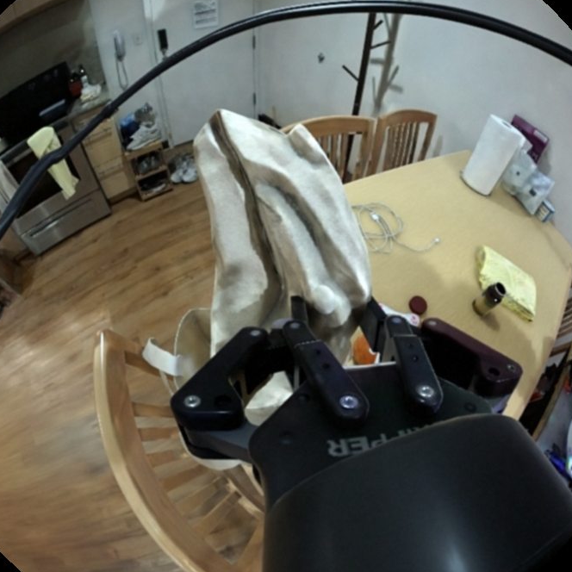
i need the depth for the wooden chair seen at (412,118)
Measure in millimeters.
That's 962 mm.
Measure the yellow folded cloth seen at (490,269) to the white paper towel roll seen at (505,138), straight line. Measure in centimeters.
Around 48.0 cm.
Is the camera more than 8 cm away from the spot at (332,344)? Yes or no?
yes
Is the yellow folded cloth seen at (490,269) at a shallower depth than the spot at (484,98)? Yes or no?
yes
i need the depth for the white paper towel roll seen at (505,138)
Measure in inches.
The depth is 22.4 in.
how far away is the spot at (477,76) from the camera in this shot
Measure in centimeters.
Around 73.2 cm.
